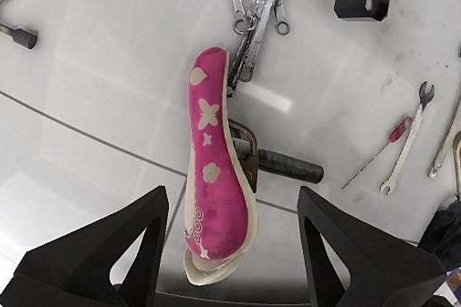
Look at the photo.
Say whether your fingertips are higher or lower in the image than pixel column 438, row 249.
higher
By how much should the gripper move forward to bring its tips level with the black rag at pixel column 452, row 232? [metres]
0.098 m
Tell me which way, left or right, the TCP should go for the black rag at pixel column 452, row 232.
right
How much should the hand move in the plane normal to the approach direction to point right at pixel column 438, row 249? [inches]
right 13.4 in; down 9.2 in
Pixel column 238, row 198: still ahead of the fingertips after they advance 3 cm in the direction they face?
yes
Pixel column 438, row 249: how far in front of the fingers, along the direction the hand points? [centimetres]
9.4 cm
